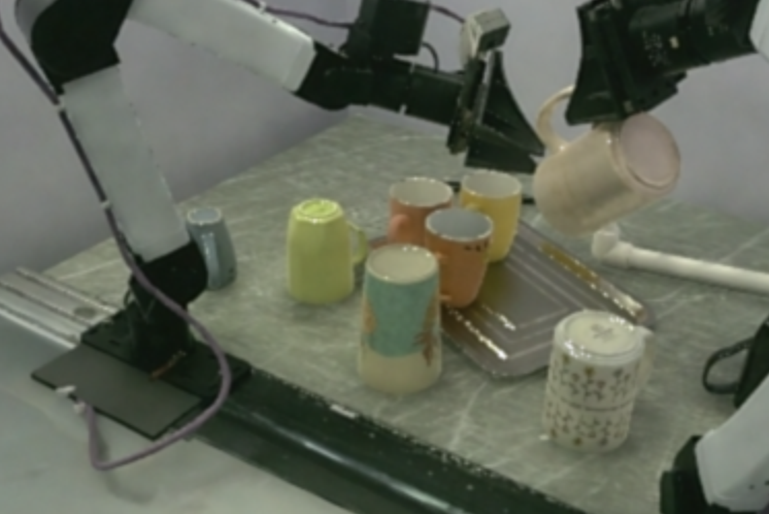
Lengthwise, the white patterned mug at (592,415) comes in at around 14.2cm.
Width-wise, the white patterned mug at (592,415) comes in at 8.9cm.
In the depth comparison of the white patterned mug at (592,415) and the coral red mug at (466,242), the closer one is the white patterned mug.
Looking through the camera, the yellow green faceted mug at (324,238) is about 103.0cm away.
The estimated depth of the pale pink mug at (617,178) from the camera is 74.3cm.
